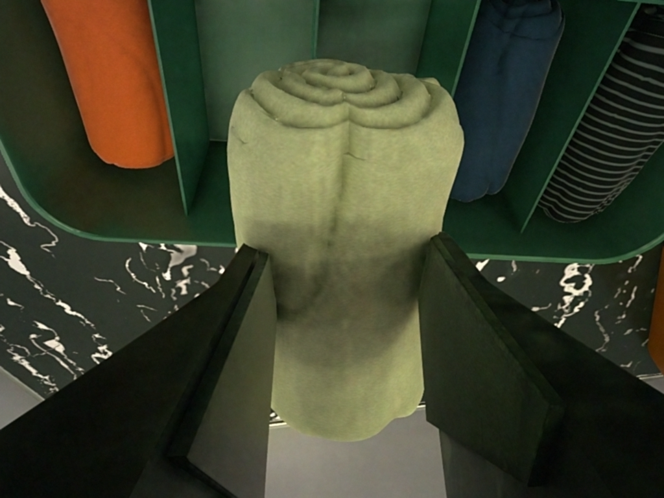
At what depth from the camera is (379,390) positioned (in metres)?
0.117

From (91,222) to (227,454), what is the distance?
185 mm

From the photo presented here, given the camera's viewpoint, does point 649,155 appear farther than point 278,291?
Yes

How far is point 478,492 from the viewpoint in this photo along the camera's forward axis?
73mm

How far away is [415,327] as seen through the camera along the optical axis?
114 millimetres

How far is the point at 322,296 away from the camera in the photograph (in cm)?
9.6

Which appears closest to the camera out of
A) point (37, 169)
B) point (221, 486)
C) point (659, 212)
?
point (221, 486)

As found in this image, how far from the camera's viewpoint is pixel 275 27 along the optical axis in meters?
0.225

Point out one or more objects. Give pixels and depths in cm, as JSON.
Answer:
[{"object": "pale green rolled cloth", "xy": [370, 190], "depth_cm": 8.0}]

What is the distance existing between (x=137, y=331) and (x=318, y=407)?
33.3 centimetres

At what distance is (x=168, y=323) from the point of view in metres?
0.067

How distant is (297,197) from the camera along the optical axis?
3.17 inches

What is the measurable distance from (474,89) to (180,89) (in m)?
0.132

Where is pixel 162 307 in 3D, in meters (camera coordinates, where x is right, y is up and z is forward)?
(-0.145, -0.050, 0.379)

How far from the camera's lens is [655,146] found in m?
0.204

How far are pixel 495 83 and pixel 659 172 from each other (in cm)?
10.2

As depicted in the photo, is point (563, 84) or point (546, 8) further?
point (563, 84)

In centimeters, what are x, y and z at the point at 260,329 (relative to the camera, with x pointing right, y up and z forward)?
(-1.4, -1.5, 8.4)
